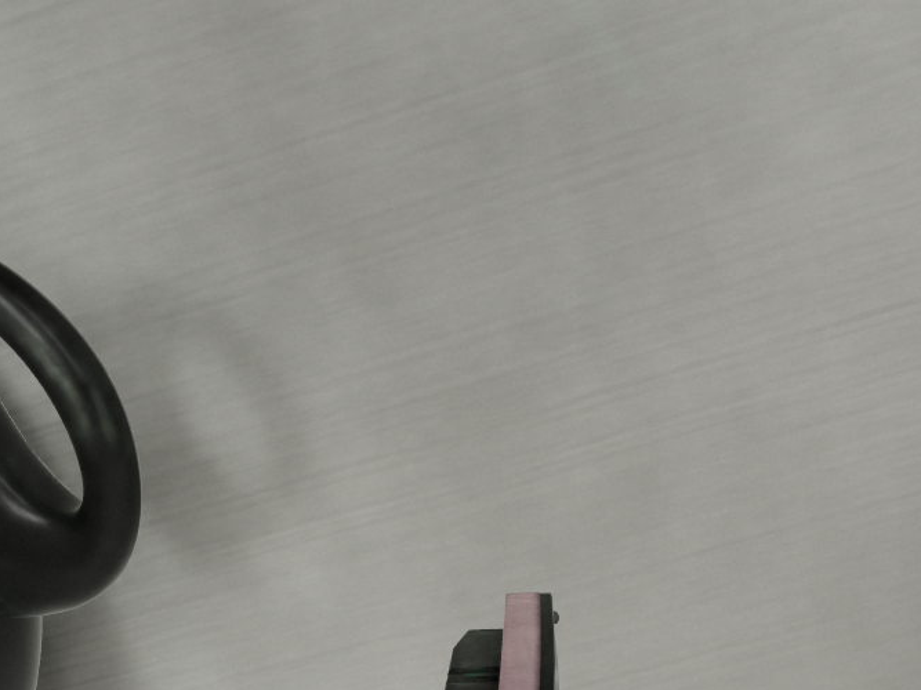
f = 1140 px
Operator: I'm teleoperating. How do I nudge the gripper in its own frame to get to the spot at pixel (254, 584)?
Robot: left by 4.6 in, down by 2.4 in, forward by 6.1 in
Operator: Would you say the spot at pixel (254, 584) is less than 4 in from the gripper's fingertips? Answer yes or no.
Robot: no
